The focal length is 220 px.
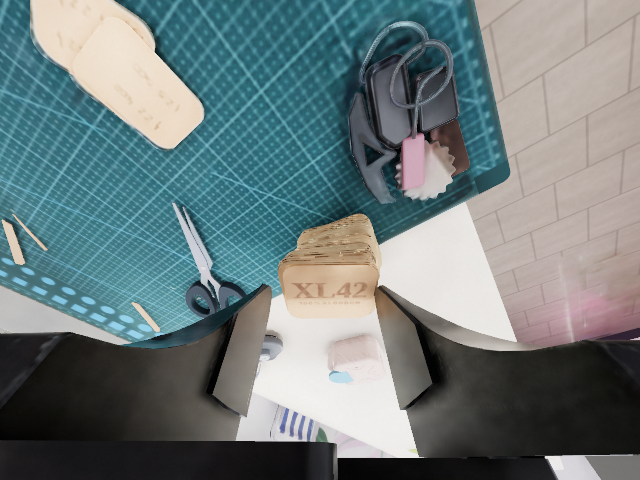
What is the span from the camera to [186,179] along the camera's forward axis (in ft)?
0.520

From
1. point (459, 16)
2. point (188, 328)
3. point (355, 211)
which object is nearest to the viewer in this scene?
point (188, 328)

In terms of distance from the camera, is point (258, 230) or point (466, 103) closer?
point (466, 103)

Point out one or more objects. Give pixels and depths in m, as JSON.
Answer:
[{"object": "black handled scissors", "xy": [196, 287], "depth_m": 0.214}, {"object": "keychain", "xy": [423, 159], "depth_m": 0.134}, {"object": "card tag", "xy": [131, 81], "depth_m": 0.120}, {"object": "stack tan tags", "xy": [347, 292], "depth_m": 0.145}]

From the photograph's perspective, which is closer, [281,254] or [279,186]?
[279,186]

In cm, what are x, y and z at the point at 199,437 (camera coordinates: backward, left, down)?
(-6.8, 3.8, 6.2)

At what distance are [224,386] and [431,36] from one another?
187 millimetres

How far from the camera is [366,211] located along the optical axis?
172 mm

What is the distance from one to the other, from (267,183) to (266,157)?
19 millimetres

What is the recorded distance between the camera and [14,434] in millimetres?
27

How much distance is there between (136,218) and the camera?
0.585ft

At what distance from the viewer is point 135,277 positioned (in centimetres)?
21.9

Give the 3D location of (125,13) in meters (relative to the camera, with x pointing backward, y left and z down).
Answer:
(-0.106, 0.095, -0.111)

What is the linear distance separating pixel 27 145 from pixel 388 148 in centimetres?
23.9

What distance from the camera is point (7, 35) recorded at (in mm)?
114

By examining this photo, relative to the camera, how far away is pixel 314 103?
0.427 feet

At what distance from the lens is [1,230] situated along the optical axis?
187mm

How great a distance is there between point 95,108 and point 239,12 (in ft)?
0.346
